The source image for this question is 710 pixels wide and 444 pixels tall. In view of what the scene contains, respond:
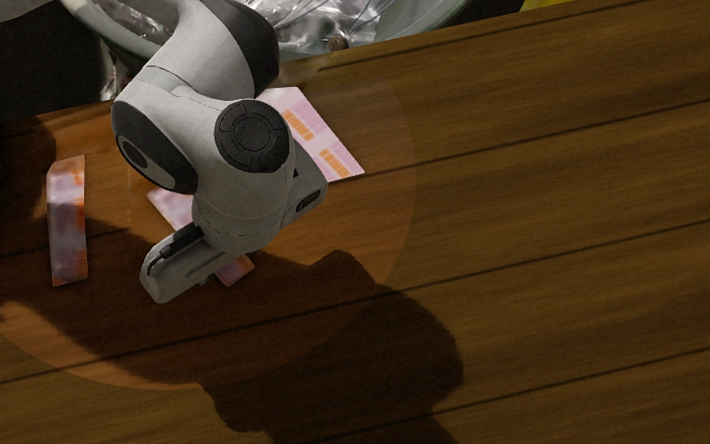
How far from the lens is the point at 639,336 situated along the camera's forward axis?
98.51 inches

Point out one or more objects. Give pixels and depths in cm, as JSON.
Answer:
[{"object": "translucent striped strip", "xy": [373, 12], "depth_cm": 282.8}, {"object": "long pink packet", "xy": [65, 230], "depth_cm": 254.3}]

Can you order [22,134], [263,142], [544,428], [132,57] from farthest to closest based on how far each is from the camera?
[132,57]
[22,134]
[544,428]
[263,142]

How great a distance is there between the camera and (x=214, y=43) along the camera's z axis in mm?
2318

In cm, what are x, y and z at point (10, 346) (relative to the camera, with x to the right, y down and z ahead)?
(-34.0, 12.3, 248.4)

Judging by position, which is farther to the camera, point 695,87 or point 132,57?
point 132,57

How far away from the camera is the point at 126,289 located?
2520mm

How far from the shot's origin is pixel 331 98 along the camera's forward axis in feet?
8.671

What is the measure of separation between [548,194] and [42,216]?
1.700ft

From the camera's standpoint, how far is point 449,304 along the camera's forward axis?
8.258ft

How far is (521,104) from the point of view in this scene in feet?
8.672

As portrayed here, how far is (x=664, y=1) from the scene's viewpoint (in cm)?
271.5

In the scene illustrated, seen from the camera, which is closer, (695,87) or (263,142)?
(263,142)

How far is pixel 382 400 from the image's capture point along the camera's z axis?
2460 millimetres

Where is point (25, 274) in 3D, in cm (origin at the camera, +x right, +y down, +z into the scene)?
(-33.1, 5.2, 252.7)

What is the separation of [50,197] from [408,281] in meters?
0.375

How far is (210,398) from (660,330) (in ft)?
1.483

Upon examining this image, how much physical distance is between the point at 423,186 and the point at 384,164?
0.159 ft
